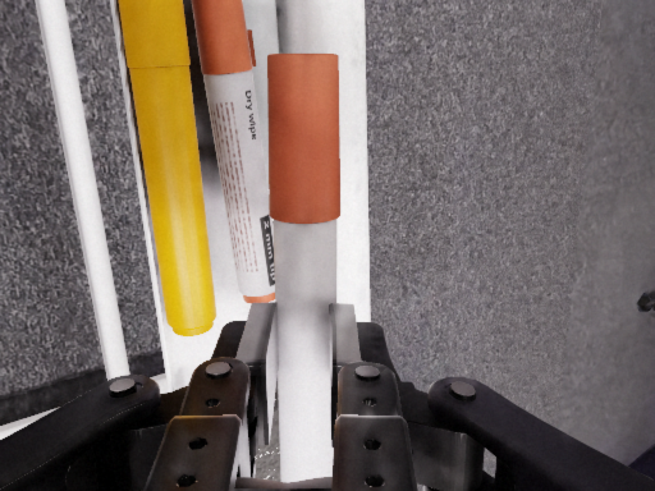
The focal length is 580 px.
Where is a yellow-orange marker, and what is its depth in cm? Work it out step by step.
Position in the image: (172, 192)
Edge pixels: (159, 66), (197, 334)
Apparent size = √((197 - 159)² + (334 - 66)²) = 271 px
True size ≈ 9.9 cm
Distance from the camera = focal length × true size / apparent size = 580 × 9.9 / 271 = 21.2 cm
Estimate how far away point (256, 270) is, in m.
0.235
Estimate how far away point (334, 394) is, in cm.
12.9
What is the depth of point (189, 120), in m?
0.203
